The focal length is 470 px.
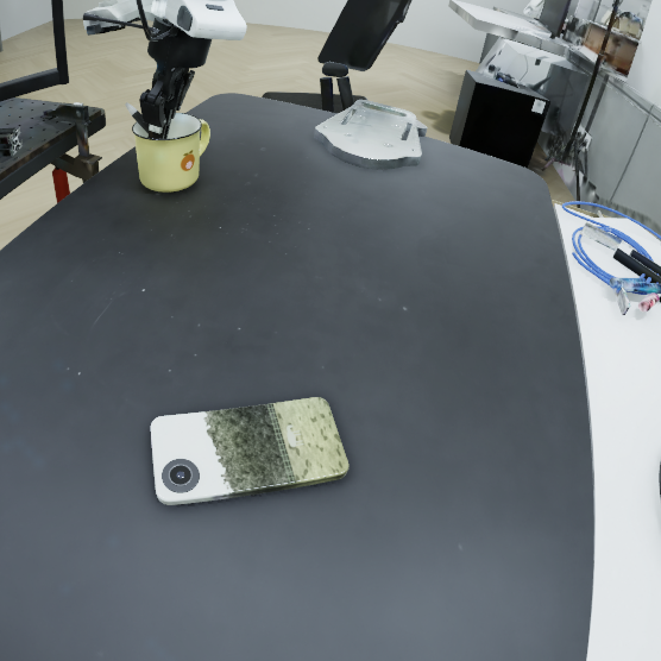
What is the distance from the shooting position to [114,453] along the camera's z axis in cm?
34.0

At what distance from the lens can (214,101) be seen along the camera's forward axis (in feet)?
2.759

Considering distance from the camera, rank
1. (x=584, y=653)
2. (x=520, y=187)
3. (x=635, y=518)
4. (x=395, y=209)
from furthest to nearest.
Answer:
1. (x=520, y=187)
2. (x=395, y=209)
3. (x=635, y=518)
4. (x=584, y=653)

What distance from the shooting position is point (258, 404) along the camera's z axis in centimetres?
39.7

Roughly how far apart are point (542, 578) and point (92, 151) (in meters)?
2.476

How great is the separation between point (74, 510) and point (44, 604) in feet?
0.257

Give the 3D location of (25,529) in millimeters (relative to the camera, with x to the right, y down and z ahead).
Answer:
(-222, 156, 279)

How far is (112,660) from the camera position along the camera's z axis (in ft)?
0.770

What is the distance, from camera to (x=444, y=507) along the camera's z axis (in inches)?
14.01

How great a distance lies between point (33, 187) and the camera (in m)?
1.781

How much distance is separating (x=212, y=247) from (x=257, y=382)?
19.7 cm

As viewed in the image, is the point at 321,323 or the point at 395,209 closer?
the point at 321,323

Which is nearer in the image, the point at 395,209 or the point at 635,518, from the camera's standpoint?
the point at 635,518

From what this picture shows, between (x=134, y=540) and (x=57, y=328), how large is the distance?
0.754 feet

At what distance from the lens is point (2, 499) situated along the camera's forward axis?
288 millimetres

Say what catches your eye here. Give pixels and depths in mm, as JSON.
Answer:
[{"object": "silver metal plate", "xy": [340, 137], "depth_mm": 746}, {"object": "yellow enamel mug", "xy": [171, 157], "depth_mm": 549}]

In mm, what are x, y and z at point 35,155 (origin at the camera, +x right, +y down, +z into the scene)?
(-409, -236, 528)

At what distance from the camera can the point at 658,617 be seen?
30.8 cm
